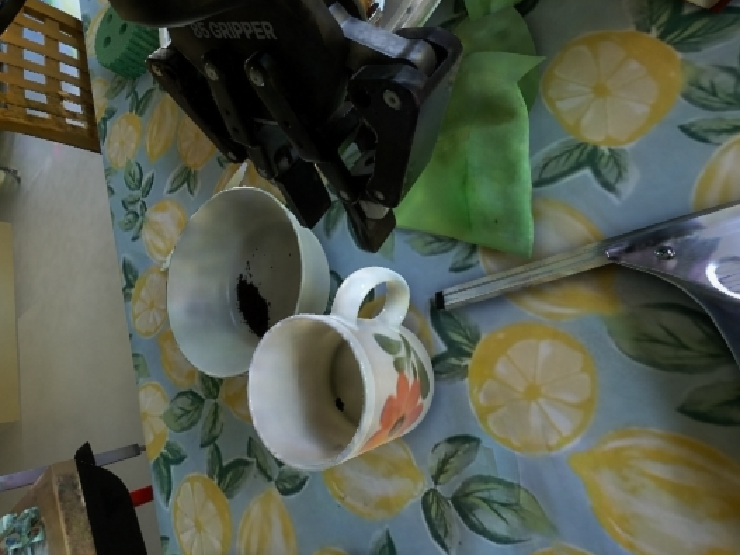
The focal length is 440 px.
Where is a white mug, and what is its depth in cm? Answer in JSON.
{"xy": [341, 366], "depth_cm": 33.1}
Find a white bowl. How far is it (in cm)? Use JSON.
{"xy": [201, 288], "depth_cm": 39.4}
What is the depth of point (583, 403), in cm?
25.3
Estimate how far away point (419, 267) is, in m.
0.32
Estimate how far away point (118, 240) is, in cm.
54.5
